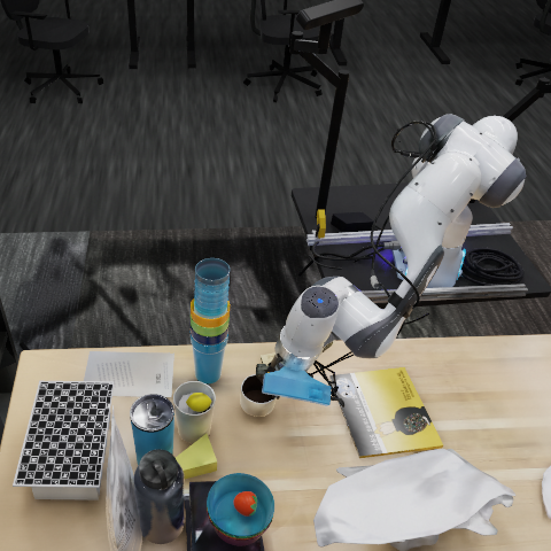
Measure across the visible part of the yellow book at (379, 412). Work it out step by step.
True size ≈ 19.4 cm
Opposite edges: (344, 417), (424, 407)
Size in pixels = sqrt((424 - 344)^2 + (417 - 407)^2) = 81 px
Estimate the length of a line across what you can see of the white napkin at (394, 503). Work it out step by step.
True size ≈ 37.2 cm
Opposite edges: (313, 518), (503, 485)
Size in pixels = sqrt((503 - 313)^2 + (518 - 485)^2) = 193 px
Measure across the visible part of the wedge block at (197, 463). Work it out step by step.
True size ≈ 6.2 cm
Opposite edges: (191, 445), (202, 474)
Size in pixels = sqrt((202 - 191)^2 + (474 - 445)^2) = 31 px
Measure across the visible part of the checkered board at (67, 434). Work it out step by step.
True size ≈ 16.3 cm
Opposite edges: (27, 429), (105, 439)
Size in pixels = sqrt((105 - 27)^2 + (439 - 429)^2) = 79 px
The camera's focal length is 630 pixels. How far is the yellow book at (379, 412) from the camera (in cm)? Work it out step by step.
Distance = focal length * true size / size in pixels = 630 * 19.4 / 81 = 150.9 cm
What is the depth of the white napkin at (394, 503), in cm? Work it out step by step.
Distance = focal length * true size / size in pixels = 630 * 37.2 / 193 = 121.4 cm
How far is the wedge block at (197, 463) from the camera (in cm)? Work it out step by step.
Distance = focal length * true size / size in pixels = 630 * 6.2 / 31 = 126.0 cm
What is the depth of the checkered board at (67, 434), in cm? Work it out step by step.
Distance = focal length * true size / size in pixels = 630 * 16.3 / 79 = 130.0 cm
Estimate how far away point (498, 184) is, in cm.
119.6
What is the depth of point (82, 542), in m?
1.214
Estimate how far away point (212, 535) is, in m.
1.172
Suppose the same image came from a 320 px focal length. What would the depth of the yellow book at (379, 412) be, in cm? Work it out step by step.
Distance = focal length * true size / size in pixels = 320 * 19.4 / 81 = 76.6 cm
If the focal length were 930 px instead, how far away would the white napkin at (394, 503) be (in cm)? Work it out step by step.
Distance = focal length * true size / size in pixels = 930 * 37.2 / 193 = 179.3 cm
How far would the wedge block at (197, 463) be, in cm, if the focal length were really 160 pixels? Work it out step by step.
Distance = focal length * true size / size in pixels = 160 * 6.2 / 31 = 32.0 cm
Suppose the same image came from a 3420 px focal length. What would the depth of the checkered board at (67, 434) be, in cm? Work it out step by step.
Distance = focal length * true size / size in pixels = 3420 * 16.3 / 79 = 705.6 cm
